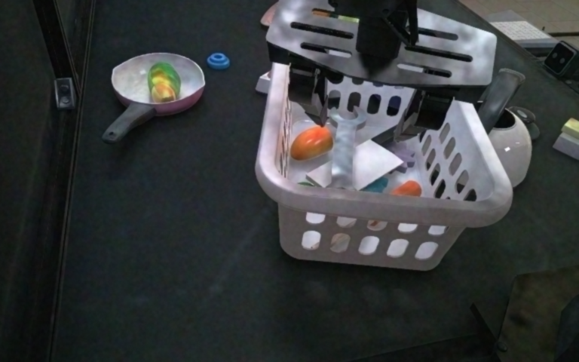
the orange red food at (317,146) to the white pan at (136,89) dist (centimetres): 27.3
3D distance between the surface at (1,136) and the blue ring at (220,60) (centimetres): 36.3
the green yellow food at (157,81) or the blue ring at (220,60) nearer camera: green yellow food
the green yellow food at (157,81)–the surface at (350,161) distance (centimetres): 26.8
the surface at (370,181) → the surface at (487,147) length (centimetres): 12.2
depth at the surface at (370,181) (centimetres): 46.8
